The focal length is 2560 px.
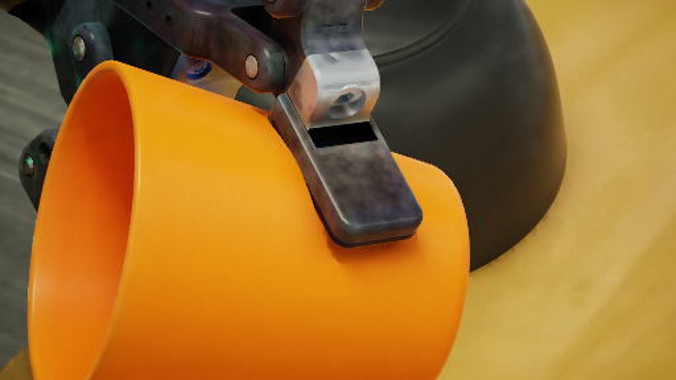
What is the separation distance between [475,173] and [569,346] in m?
0.062

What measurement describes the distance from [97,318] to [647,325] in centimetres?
26.7

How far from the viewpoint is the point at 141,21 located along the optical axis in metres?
0.588

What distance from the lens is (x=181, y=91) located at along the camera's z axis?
1.810 ft

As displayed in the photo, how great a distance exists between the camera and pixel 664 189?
0.863 metres

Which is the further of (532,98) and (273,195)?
(532,98)

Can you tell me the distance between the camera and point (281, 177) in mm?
546

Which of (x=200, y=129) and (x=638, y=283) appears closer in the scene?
(x=200, y=129)

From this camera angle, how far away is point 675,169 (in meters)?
0.872

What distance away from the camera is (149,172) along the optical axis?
52.9 cm

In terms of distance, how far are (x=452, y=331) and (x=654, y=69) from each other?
0.371m

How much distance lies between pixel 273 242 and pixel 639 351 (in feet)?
0.933

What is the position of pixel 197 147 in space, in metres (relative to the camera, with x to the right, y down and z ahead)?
(-0.030, -0.009, 0.538)

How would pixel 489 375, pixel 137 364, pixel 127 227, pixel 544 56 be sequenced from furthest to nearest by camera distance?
1. pixel 544 56
2. pixel 489 375
3. pixel 127 227
4. pixel 137 364

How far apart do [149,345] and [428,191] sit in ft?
0.249

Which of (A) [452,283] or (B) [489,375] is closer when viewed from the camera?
(A) [452,283]

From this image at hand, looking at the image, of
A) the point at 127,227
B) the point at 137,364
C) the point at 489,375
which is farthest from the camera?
the point at 489,375

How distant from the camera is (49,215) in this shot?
595 mm

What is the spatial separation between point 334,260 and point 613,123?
1.178ft

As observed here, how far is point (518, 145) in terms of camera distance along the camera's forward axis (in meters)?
0.825

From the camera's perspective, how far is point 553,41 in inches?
36.52

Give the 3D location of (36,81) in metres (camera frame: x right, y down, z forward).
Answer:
(-0.249, -0.090, 2.107)

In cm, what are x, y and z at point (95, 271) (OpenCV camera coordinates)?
(-5.7, 1.9, 59.7)
